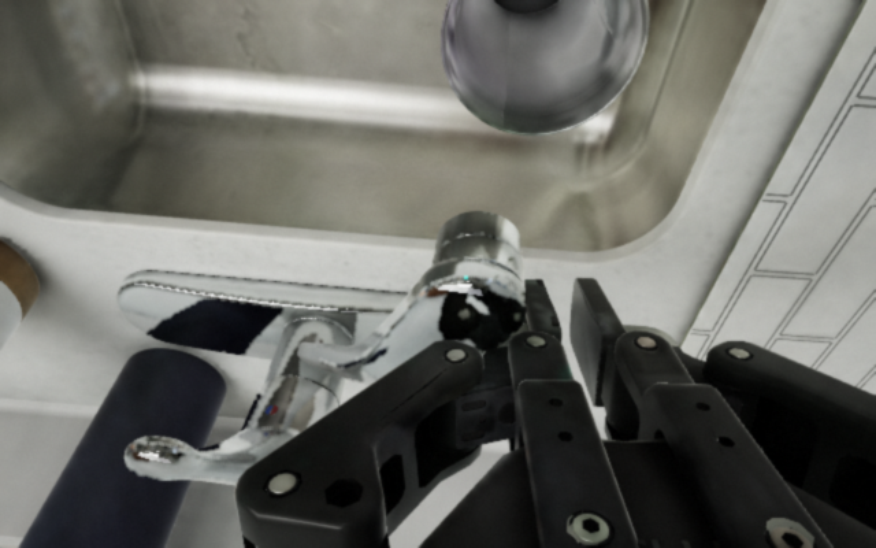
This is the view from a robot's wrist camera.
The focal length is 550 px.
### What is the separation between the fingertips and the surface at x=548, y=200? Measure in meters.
0.212 m.

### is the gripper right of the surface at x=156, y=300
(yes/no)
Yes.

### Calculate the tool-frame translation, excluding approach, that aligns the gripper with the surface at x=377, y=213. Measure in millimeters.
83 mm left / 21 mm down.

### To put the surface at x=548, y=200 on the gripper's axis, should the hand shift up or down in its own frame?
Down.

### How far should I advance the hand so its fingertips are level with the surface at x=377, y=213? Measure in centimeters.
17.5 cm.

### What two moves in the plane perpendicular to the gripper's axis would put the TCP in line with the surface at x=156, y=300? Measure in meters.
0.213 m left / 0.067 m down.

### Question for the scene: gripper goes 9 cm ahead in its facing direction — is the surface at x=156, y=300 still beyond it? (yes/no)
Yes.

